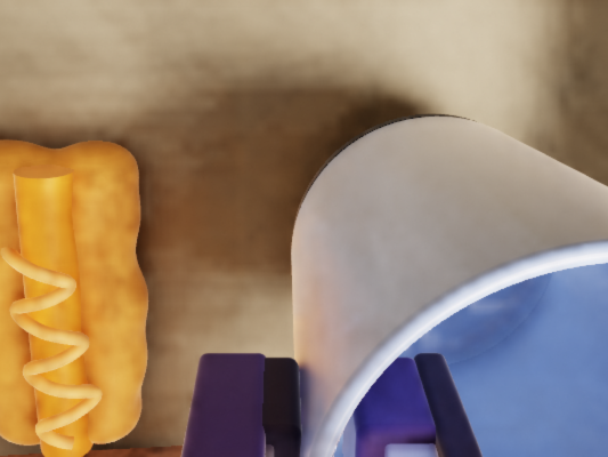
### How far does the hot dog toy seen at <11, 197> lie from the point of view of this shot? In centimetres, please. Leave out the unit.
20.4

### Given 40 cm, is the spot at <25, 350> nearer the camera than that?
Yes

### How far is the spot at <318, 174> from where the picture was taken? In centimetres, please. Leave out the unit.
19.0

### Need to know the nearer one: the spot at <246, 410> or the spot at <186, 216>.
spot at <246, 410>

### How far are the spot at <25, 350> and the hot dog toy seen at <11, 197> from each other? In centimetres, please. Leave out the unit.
4.7

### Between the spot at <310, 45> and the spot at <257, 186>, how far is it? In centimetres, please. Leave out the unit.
4.5

